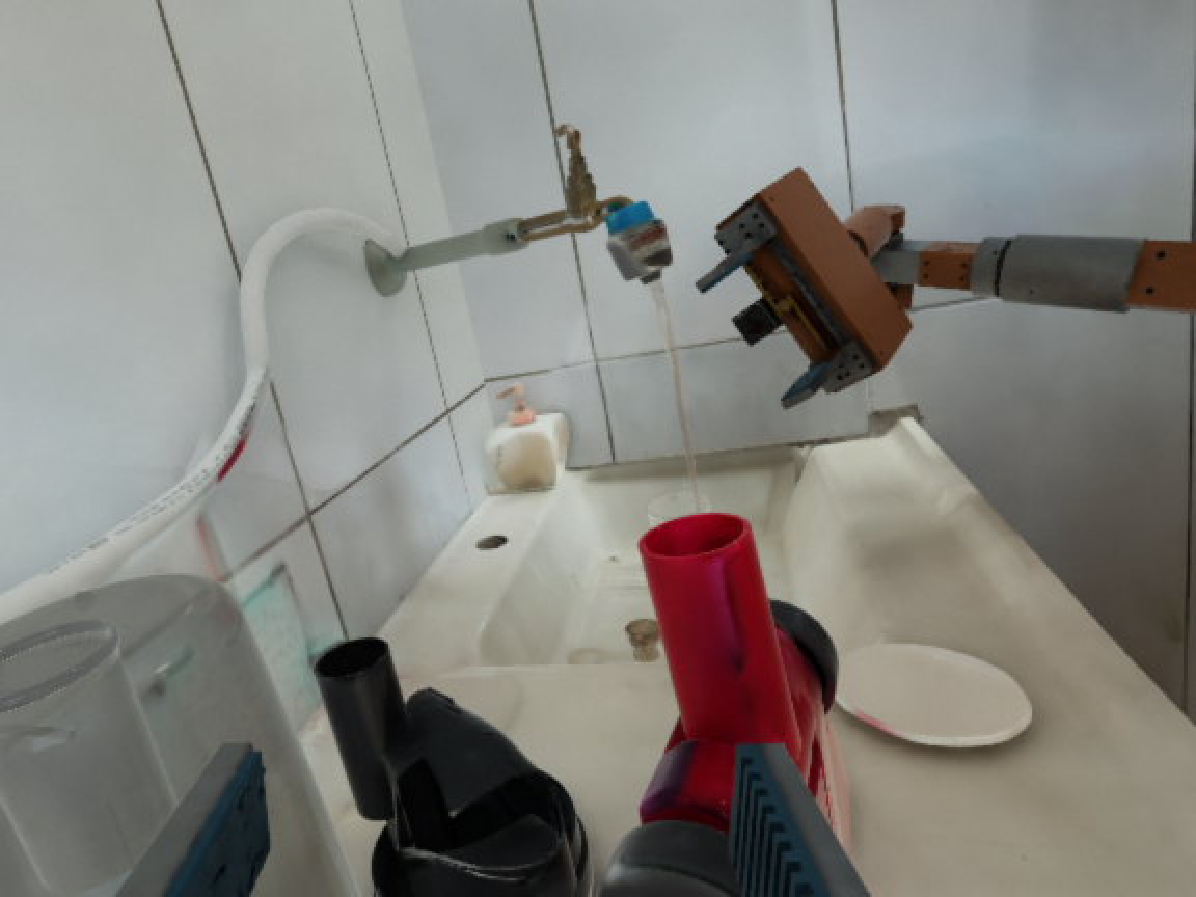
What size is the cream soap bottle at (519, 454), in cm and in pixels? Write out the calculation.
Actual size ≈ 9.6 cm
Opposite edges: (490, 459), (566, 448)
Size in the image = √((566 - 490)² + (459 - 448)²) = 77 px
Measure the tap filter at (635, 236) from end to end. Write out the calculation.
Actual size ≈ 5.7 cm
Opposite edges: (621, 207), (656, 277)
Size in the image = √((656 - 621)² + (277 - 207)²) = 78 px
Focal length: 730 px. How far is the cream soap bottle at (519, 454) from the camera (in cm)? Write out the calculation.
Depth = focal length × actual size / size in the image = 730 × 9.6 / 77 = 91.0 cm
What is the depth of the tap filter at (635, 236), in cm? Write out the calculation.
Depth = focal length × actual size / size in the image = 730 × 5.7 / 78 = 53.3 cm
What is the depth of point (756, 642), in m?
0.220
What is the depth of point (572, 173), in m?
0.553
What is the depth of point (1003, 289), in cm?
61.2
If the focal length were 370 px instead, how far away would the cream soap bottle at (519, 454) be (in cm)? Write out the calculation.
Depth = focal length × actual size / size in the image = 370 × 9.6 / 77 = 46.1 cm
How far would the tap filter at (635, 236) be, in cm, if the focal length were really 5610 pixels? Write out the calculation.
Depth = focal length × actual size / size in the image = 5610 × 5.7 / 78 = 410.0 cm
